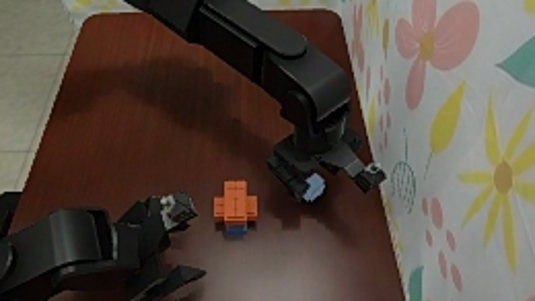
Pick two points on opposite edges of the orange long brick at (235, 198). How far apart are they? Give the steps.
Real span ≈ 6.3 cm
Opposite edges: (235, 181), (235, 224)
Span in the image = 224 - 181 = 43 px
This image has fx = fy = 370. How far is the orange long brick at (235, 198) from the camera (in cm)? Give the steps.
Depth = focal length × real span / span in the image = 370 × 6.3 / 43 = 54.2 cm
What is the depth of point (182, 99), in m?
0.72
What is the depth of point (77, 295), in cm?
53.0
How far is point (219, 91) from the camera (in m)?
0.73
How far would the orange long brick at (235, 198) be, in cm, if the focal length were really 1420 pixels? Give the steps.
Depth = focal length × real span / span in the image = 1420 × 6.3 / 43 = 208.0 cm
